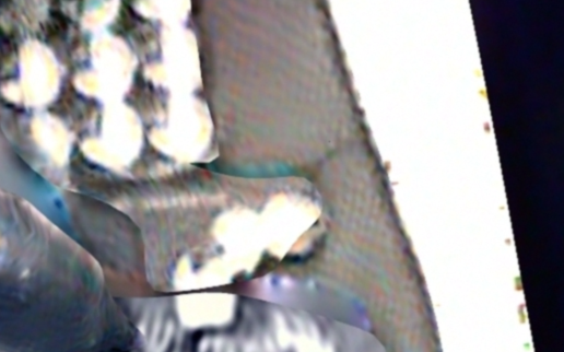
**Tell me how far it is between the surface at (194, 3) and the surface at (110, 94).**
Around 4.6 centimeters.

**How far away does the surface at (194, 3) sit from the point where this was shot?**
Around 85.9 centimeters.

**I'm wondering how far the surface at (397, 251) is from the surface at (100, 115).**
Around 11.4 centimeters.

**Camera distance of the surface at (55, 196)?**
Around 83.9 centimeters.

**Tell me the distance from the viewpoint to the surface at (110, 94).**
Around 84.3 centimeters.

